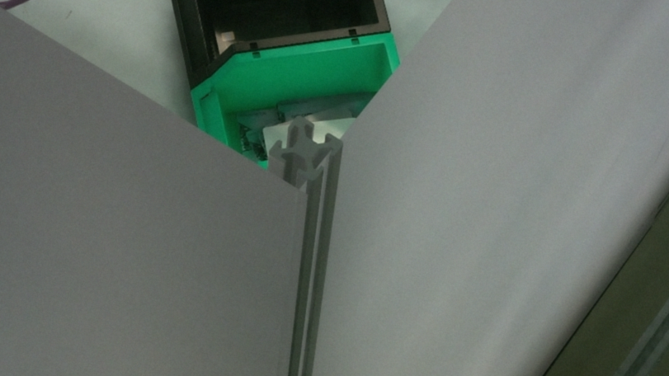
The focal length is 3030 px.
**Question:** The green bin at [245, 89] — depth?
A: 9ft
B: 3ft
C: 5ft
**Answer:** A

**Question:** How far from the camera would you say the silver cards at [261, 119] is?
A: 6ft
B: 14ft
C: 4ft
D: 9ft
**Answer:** D

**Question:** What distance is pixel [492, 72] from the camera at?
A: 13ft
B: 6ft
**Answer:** B

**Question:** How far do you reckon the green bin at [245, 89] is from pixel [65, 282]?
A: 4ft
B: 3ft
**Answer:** B

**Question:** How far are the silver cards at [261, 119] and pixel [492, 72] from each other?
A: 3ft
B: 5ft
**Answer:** A

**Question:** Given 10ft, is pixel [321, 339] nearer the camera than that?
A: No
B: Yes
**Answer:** B

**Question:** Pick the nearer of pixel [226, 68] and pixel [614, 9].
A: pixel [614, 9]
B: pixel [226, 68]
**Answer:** A

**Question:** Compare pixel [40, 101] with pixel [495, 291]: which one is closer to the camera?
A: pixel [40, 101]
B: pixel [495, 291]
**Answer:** A

